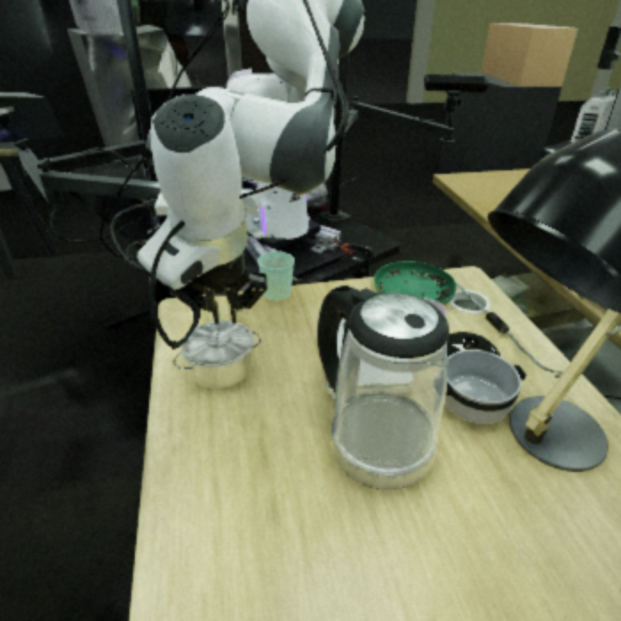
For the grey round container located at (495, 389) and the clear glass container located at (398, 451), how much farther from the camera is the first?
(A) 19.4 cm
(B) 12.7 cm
(A) 19.4 cm
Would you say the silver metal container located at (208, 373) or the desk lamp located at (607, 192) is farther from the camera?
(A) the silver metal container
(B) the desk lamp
(A) the silver metal container
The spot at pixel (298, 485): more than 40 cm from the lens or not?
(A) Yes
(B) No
(A) Yes
